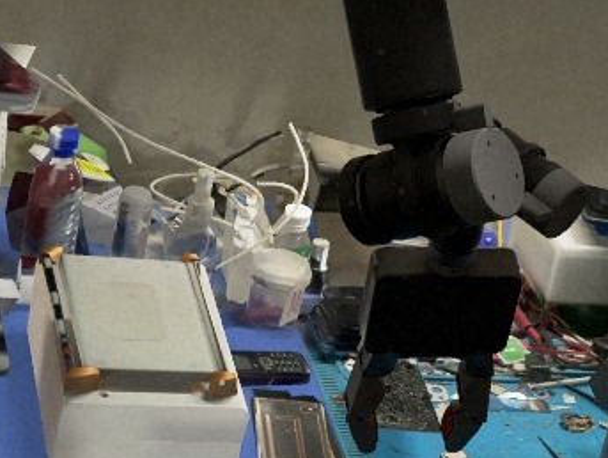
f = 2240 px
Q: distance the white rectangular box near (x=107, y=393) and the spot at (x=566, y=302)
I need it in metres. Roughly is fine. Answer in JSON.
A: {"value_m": 0.7}
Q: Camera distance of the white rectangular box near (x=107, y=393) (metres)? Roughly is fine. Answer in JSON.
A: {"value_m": 2.2}
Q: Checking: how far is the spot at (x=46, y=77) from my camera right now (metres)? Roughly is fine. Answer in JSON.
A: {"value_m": 2.6}
